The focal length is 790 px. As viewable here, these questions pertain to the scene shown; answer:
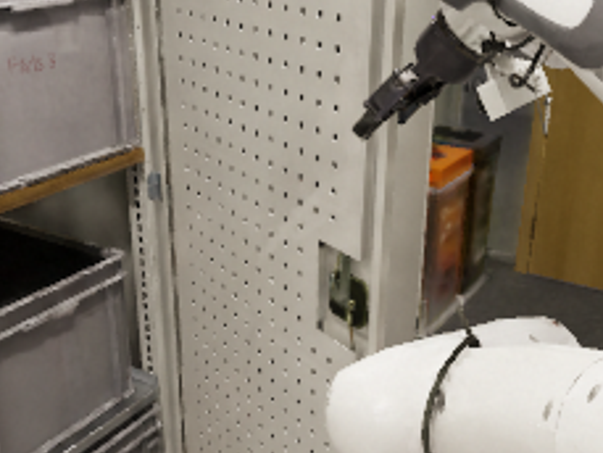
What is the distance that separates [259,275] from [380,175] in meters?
0.372

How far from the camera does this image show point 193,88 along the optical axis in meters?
1.334

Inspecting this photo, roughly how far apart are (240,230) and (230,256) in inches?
2.77

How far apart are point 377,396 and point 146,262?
105.7 centimetres

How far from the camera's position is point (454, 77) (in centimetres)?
84.1

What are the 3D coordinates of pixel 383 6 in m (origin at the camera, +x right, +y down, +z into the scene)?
(0.099, -0.261, 0.944)

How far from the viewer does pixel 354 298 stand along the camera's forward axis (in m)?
1.097

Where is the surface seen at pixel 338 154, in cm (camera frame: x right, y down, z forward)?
(5.0, -9.5, 104.7)

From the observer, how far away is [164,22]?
1368 mm

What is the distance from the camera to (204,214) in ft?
4.598

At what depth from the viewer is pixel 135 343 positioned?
1765 millimetres

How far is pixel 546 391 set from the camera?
525 millimetres

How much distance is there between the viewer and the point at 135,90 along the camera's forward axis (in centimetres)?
151.3

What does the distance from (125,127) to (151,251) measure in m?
0.263

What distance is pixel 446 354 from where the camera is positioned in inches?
24.76

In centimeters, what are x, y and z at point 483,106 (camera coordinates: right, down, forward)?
(18.8, -12.3, 80.8)
